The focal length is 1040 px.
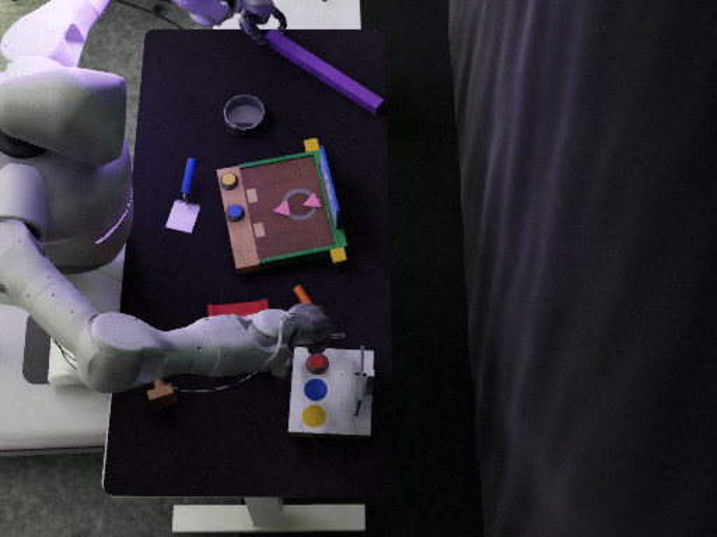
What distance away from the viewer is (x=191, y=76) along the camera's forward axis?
258.9cm

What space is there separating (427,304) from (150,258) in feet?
3.414

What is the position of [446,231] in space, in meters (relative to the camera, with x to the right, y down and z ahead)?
(0.274, -0.116, 3.256)

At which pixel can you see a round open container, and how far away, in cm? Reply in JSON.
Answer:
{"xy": [240, 112], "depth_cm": 254.3}

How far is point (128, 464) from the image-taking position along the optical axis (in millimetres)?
2186

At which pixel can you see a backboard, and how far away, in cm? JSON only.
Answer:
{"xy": [324, 169], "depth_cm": 237.7}

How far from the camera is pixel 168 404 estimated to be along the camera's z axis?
2227 millimetres

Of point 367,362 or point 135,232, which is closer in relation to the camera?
point 367,362

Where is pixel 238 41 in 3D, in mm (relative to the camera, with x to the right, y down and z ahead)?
(-304, -577, 2636)

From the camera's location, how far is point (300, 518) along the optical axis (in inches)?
112.43

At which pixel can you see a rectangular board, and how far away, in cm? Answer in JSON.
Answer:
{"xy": [304, 244], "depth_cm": 236.9}

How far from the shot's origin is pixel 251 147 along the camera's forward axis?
98.79 inches

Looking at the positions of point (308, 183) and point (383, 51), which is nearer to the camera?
point (308, 183)

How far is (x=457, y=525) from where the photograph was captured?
9.460ft

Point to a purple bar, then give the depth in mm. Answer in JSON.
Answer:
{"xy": [315, 62], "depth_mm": 2576}

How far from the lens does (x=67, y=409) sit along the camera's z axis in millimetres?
2792

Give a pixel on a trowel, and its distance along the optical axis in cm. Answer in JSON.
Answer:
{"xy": [178, 216], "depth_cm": 242.7}

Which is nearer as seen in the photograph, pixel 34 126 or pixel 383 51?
pixel 34 126

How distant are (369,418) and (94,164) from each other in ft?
2.510

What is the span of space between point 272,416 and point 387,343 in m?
0.301

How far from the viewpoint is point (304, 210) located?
240.4cm

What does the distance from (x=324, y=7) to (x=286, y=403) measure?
4.167 feet
